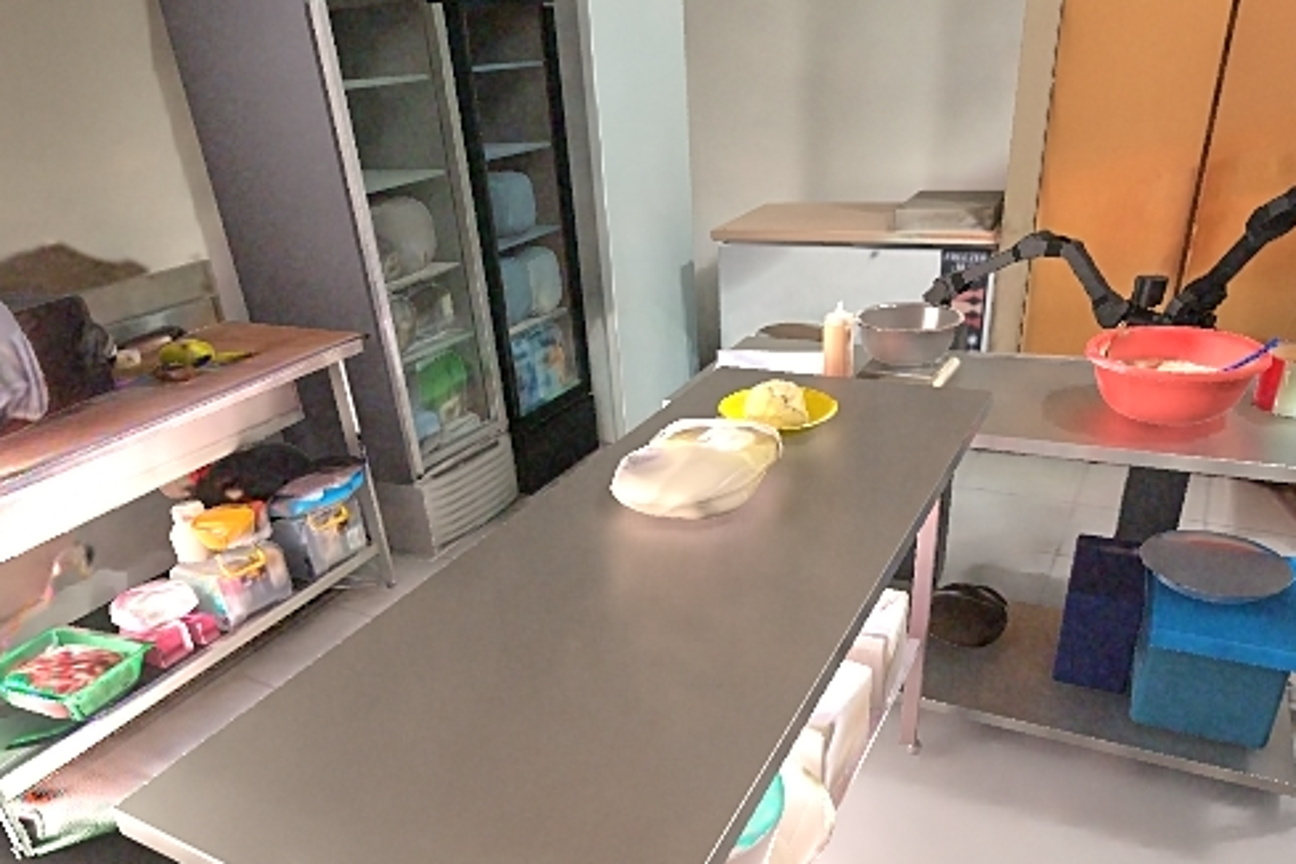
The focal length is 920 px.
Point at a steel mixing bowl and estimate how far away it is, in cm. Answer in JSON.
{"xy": [891, 343], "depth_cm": 203.0}
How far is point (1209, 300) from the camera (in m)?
2.182
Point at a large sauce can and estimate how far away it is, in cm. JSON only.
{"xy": [1286, 388], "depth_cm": 181.7}
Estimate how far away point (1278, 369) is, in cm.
182.0
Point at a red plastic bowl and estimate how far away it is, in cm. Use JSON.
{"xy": [1225, 351], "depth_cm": 189.8}
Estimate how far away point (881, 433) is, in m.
1.686
